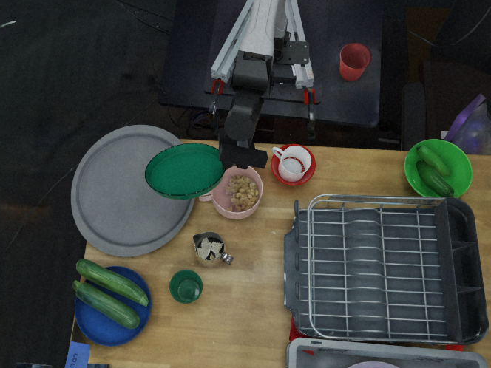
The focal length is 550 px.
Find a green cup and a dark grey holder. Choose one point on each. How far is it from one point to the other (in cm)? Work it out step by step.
Green cup: pixel (184, 280), depth: about 133.5 cm
Dark grey holder: pixel (458, 219), depth: about 126.8 cm
Offset across the image: about 65.0 cm
Depth offset = 133.5 - 126.8 = 6.7 cm
Total distance = sqrt(offset across the image^2 + depth offset^2) = sqrt(65.0^2 + 6.7^2) = 65.3 cm
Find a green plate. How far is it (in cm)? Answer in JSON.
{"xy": [163, 172], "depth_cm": 125.6}
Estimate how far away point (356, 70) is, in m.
1.402
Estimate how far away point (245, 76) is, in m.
1.042
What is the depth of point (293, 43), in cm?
146.2
